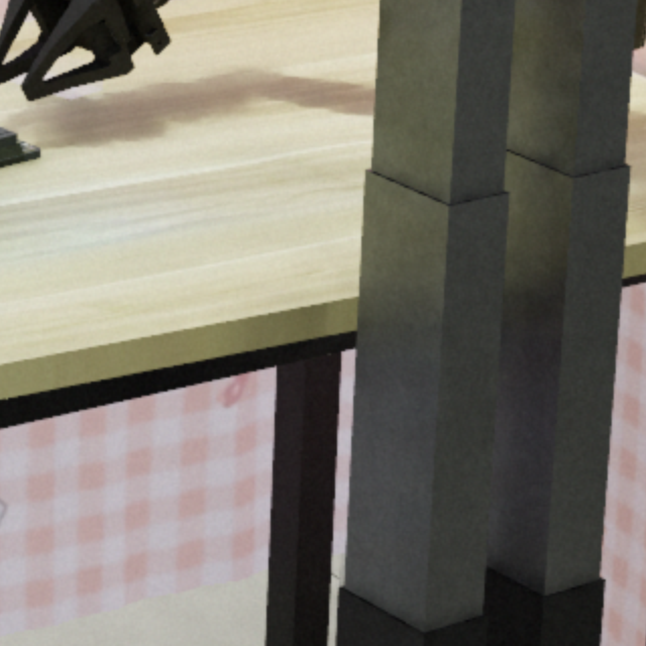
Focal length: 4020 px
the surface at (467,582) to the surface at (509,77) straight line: 0.31 m.
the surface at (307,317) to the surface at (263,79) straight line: 0.46 m.
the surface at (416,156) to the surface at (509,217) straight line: 0.11 m.
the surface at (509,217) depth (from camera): 2.37 m.
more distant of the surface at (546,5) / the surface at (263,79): The surface at (263,79).
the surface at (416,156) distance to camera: 2.28 m.
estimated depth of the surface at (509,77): 2.27 m.
